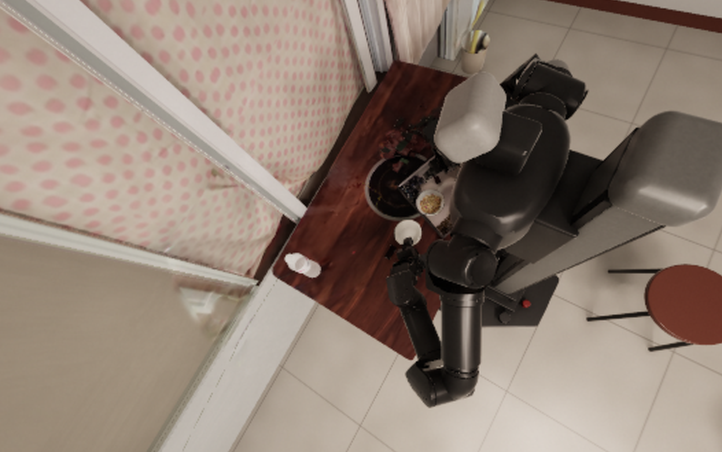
<question>How far back from the lens is the large round black board at [393, 208] (meters)? A rough figure will do.</question>
<answer>That's 1.3 metres.</answer>
<question>Distance of the stool at [685, 291] from the lens (meters)? A rough figure will do.</question>
<answer>1.2 metres from the camera.</answer>
<question>How far is the point at [623, 52] from me, looking through this camera (meters)? A rough figure will do.</question>
<answer>It's about 2.1 metres away.</answer>
